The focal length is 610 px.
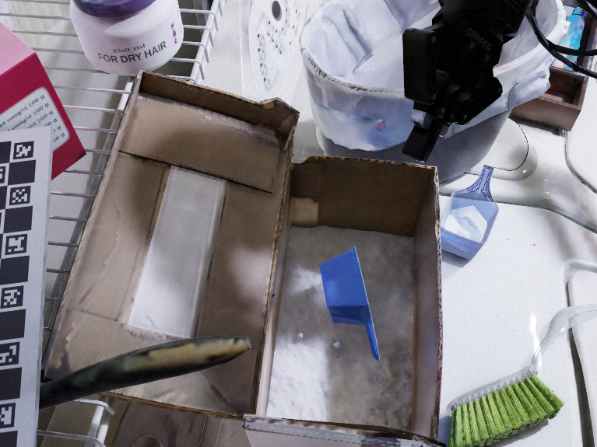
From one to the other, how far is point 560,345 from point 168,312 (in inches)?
21.46

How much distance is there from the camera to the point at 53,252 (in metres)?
1.027

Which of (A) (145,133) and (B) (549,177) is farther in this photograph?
(B) (549,177)

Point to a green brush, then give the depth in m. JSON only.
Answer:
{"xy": [480, 404], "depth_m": 0.730}

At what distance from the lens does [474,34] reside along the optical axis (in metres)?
0.511

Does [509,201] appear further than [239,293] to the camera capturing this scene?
Yes

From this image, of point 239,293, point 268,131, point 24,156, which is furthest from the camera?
point 268,131

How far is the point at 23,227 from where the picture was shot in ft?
1.458

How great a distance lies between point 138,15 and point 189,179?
166 millimetres

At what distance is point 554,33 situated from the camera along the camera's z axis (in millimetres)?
700

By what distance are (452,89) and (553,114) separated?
0.518 meters

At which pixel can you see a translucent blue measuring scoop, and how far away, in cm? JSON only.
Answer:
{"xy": [460, 218], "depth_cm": 86.5}

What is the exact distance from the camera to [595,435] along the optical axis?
75.1 cm

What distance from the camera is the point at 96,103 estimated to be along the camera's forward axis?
1.139 meters

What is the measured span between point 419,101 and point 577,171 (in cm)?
55.4

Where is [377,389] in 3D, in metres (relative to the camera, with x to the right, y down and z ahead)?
(0.084, 0.177, 0.655)

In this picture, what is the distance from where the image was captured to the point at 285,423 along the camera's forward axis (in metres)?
0.399

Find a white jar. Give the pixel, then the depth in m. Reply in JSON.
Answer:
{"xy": [147, 50], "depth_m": 0.602}

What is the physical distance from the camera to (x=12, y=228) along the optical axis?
444 millimetres

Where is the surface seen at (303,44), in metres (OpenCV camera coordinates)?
(0.006, -0.209, 0.718)
